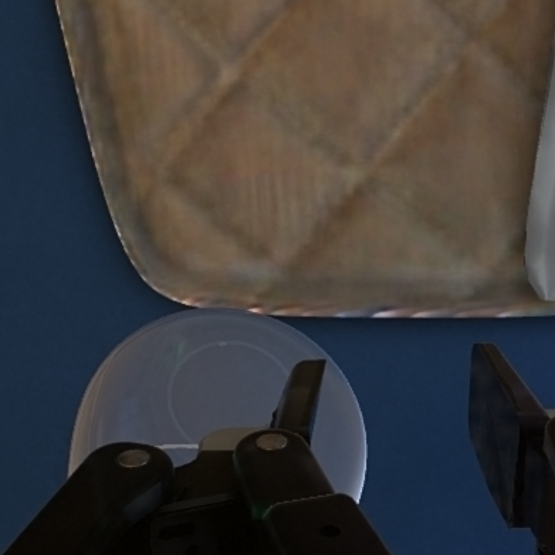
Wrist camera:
The metal spoon seen at column 554, row 156 has a depth from the camera of 0.258 m.
Point column 202, row 470 has a depth from the camera of 0.126 m.
Point column 148, row 487 has a depth from the camera of 0.112 m.
